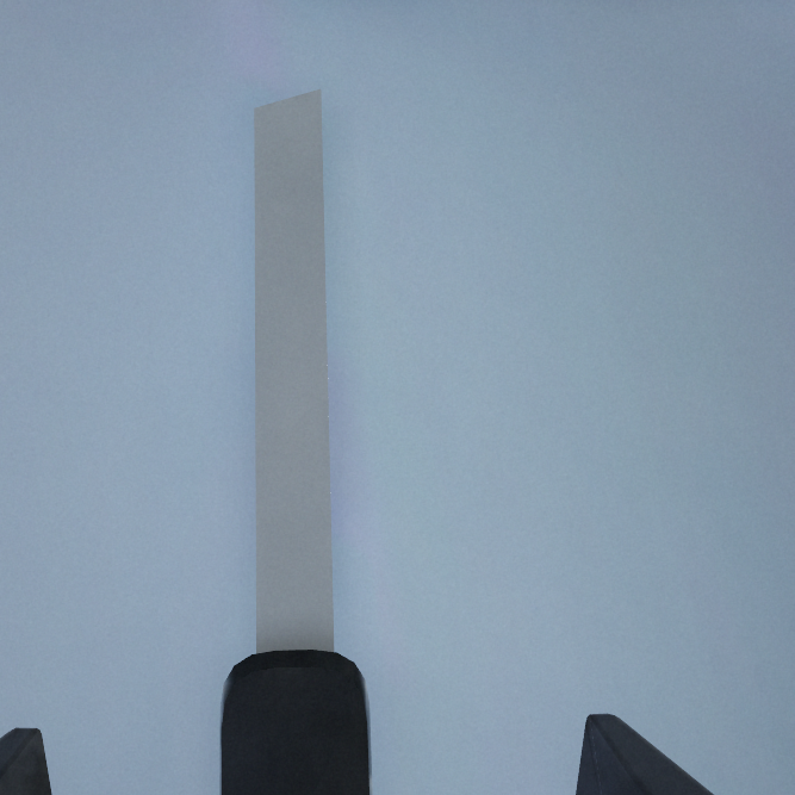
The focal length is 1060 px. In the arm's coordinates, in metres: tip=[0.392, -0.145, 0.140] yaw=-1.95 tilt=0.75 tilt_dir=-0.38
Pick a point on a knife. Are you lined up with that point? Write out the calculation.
Knife: at (298, 688)
Going straight down, the gripper lands at: (319, 763)
Offset right in the image: about -0.003 m
Offset up in the image: about 0.011 m
Image right, in the arm's axes = (cos(yaw), sin(yaw)) = (cos(-1.95), sin(-1.95)) = (-0.370, -0.929)
Image up, in the arm's axes = (-sin(yaw), cos(yaw)) = (0.929, -0.370)
Move = offset right * image right + offset up * image up = -0.003 * (-0.370, -0.929) + 0.011 * (0.929, -0.370) = (0.011, -0.001) m
Target = tip + move = (0.392, -0.145) + (0.011, -0.001) = (0.403, -0.146) m
Length of the move = sqrt(0.011^2 + (-0.001)^2) = 0.011 m
Lined up (within 0.02 m)? 0.011 < 0.02, so yes
